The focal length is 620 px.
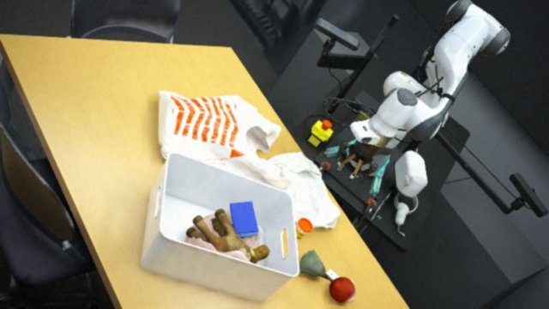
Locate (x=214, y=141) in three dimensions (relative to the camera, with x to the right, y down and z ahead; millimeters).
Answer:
(-179, -40, 1854)

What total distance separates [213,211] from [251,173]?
0.583 ft

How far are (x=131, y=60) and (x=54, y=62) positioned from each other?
279 millimetres

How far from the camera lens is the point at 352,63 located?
92.71 inches

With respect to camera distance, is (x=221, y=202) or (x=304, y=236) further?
(x=304, y=236)

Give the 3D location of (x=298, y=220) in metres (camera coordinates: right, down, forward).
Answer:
(0.074, 0.206, 1.943)

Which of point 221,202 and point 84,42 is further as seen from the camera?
point 84,42

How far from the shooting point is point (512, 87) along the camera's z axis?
3.20 meters

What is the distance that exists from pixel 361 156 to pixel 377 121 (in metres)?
0.15

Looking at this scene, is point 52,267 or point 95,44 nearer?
point 52,267

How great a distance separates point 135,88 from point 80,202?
53.6 centimetres

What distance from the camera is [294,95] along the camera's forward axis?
383.1 centimetres

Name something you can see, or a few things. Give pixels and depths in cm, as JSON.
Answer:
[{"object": "blue sponge", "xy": [248, 227], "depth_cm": 165.7}, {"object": "red plush toy", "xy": [338, 284], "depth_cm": 177.7}, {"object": "brown plush toy", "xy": [236, 243], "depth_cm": 161.5}, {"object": "stop button", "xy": [321, 135], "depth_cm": 234.8}]

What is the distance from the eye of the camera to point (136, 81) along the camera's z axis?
203.0 centimetres

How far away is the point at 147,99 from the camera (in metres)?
1.99

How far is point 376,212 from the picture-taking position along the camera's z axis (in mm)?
2255

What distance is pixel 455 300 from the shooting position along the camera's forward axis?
3.14m

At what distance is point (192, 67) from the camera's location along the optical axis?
7.378ft
